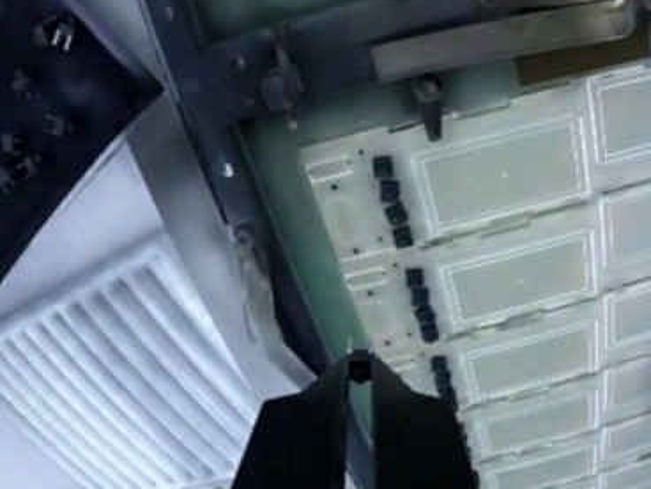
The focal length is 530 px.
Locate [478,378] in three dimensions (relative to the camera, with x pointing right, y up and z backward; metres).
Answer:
(0.063, -0.057, -0.211)

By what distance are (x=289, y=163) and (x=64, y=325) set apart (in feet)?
0.640

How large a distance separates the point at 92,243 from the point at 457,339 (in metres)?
0.187

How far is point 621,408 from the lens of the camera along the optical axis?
220 millimetres

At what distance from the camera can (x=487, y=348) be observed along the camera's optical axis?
203 millimetres

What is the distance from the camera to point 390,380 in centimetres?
9.2

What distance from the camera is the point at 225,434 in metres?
0.319

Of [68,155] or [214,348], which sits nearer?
[68,155]

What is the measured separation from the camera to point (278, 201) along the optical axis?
0.584 ft

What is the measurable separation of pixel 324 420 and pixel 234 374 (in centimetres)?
22.9

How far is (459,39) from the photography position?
12.9cm

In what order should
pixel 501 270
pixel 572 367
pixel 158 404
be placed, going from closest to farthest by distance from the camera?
pixel 501 270 → pixel 572 367 → pixel 158 404

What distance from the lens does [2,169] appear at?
0.163 m

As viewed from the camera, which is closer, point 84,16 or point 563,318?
point 84,16

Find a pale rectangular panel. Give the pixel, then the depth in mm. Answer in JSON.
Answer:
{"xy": [384, 280], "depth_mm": 189}

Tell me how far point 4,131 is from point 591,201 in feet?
0.682

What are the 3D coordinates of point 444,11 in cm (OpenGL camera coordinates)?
(3.2, 6.3, -13.2)

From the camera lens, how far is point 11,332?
285 mm
